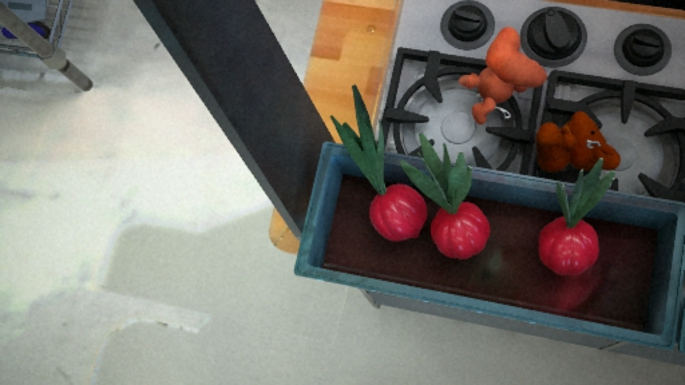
Prompt: Could you work out the distance between the red radish at pixel [455, 217] and point [585, 321]?
Response: 4.4 inches

Prompt: Can you see whether the stove knob at pixel [554, 42] or the toy radish at pixel [567, 253] is farther from the camera?
Response: the stove knob

Prompt: Which lies at a shorter distance from the camera: the red radish at pixel [455, 217] or the orange red toy at pixel [574, 146]?
Response: the red radish

Prompt: Depth reading at the salmon pink toy at pixel [511, 78]?
Response: 27.5 inches

